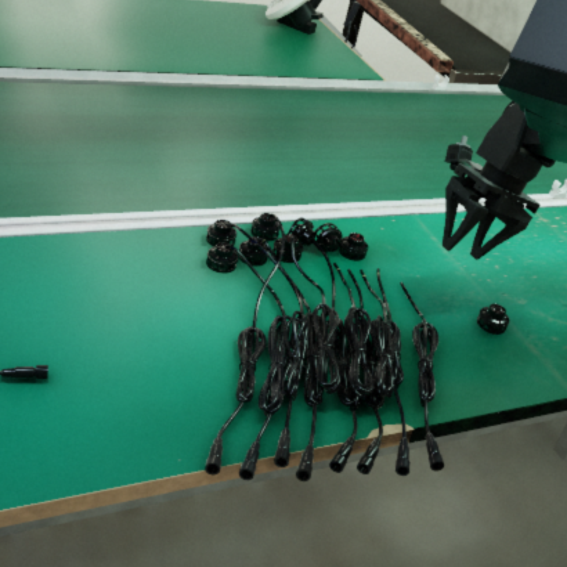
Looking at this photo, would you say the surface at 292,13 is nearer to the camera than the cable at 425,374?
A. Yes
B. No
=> B.
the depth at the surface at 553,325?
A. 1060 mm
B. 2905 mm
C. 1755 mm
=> A.
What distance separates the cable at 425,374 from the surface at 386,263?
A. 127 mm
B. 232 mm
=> B.
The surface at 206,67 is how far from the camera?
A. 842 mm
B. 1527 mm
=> B.
